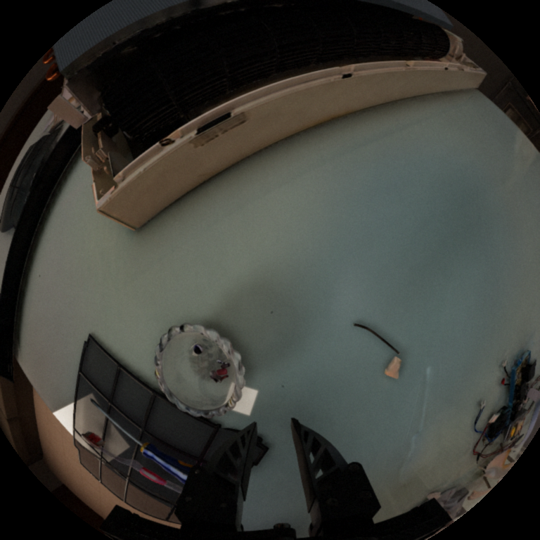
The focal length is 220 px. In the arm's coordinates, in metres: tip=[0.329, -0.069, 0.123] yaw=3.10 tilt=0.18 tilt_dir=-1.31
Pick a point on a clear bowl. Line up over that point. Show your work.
Clear bowl: pixel (179, 372)
Where the gripper would land: (277, 385)
Error right in the image ~ -0.098 m
Error up in the image ~ 0.010 m
Image right, in the arm's axes = (cos(yaw), sin(yaw)) = (cos(3.10), sin(3.10)) = (-0.999, 0.042)
Image up, in the arm's axes = (-sin(yaw), cos(yaw)) = (-0.042, -0.999)
Move = error right * image right + error up * image up = -0.098 * (-0.999, 0.042) + 0.010 * (-0.042, -0.999) = (0.097, -0.014) m
New position = tip + move = (0.329, -0.069) + (0.097, -0.014) = (0.426, -0.083) m
Length of the move = sqrt(0.097**2 + (-0.014)**2) = 0.098 m
Lined up before moving (within 0.02 m)? 0.098 >= 0.02, so no
